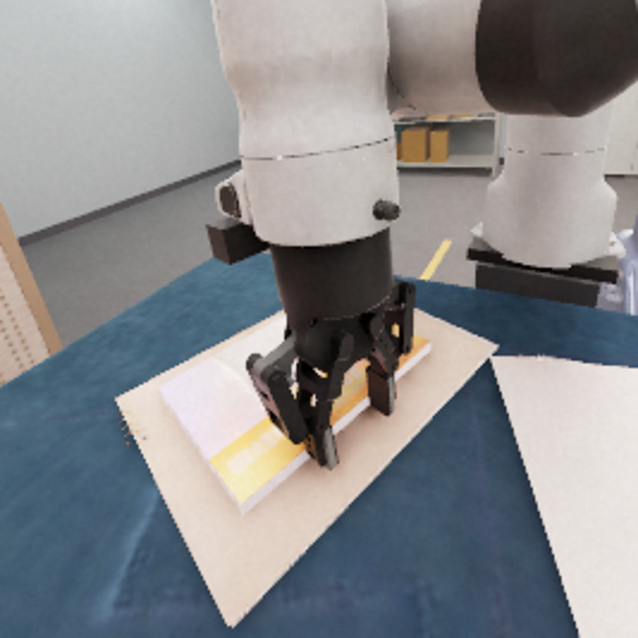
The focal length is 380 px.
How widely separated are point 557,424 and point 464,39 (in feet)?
0.92

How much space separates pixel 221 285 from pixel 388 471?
0.34 m

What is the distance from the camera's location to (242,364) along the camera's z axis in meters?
0.38

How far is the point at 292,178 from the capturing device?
0.551ft

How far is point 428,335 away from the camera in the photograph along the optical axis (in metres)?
0.40

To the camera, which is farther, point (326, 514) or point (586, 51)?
point (326, 514)

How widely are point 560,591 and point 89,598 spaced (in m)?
0.26

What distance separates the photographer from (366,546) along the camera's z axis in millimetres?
264

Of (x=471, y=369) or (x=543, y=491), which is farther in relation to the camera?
(x=471, y=369)

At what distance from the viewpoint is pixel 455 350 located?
0.38m

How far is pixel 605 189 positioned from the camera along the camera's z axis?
1.397 feet

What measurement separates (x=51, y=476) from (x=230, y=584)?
17.1cm

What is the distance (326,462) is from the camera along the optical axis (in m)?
0.29

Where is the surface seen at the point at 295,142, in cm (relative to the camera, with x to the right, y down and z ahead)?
(-1.1, -8.5, 15.8)

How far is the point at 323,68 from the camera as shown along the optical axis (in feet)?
0.46

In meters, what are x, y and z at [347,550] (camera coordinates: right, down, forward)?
(0.017, 0.124, 0.263)
